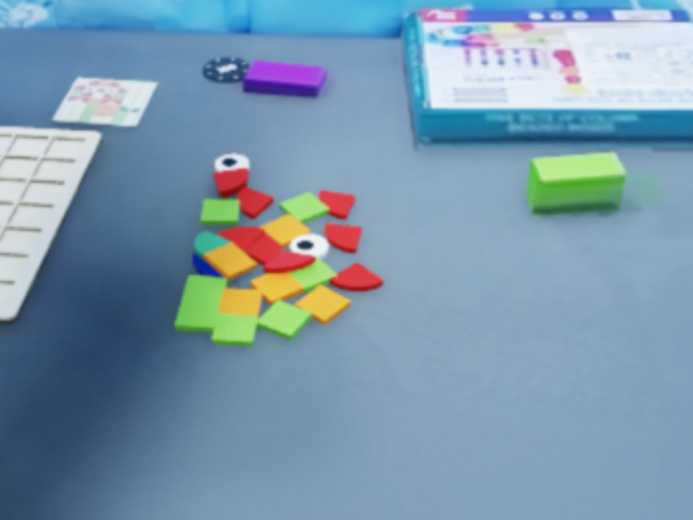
distance between the surface at <296, 87> and the pattern card at pixel <83, 103>: 16.8 centimetres
camera proximity the green rectangular block at pixel <579, 187> vs the surface at <296, 87>: the green rectangular block at pixel <579, 187>
camera depth of the game box at pixel <563, 83>: 93.4 centimetres
the pattern card at pixel <83, 103> camera distance: 96.0 centimetres
